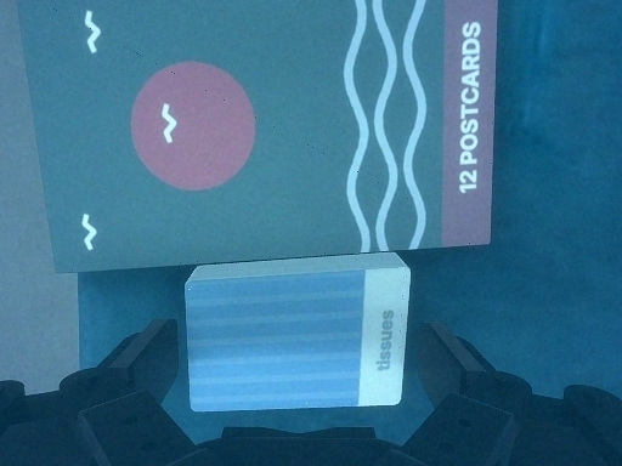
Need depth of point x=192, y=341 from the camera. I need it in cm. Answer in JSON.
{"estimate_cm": 14.7}
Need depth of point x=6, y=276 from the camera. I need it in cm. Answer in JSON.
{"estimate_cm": 91.7}
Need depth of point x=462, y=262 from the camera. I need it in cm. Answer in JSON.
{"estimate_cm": 16.8}
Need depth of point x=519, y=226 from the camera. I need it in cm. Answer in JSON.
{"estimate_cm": 16.6}
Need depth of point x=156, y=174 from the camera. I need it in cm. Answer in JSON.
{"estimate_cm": 14.0}
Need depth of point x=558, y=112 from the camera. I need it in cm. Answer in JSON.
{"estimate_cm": 15.8}
